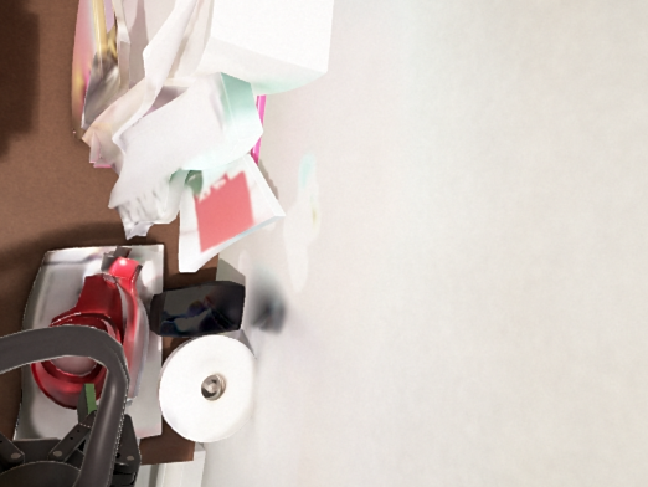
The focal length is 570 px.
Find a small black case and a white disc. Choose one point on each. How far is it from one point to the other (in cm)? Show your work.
Small black case: at (226, 297), depth ~ 63.1 cm
White disc: at (196, 353), depth ~ 60.8 cm
Difference in the image plane ~ 6.2 cm
Depth difference = 63.1 - 60.8 = 2.3 cm
Distance = sqrt(difference in the image plane**2 + depth difference**2) = sqrt(6.2**2 + 2.3**2) = 6.6 cm
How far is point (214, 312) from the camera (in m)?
0.62
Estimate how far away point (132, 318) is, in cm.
61.5
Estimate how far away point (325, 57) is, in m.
0.45
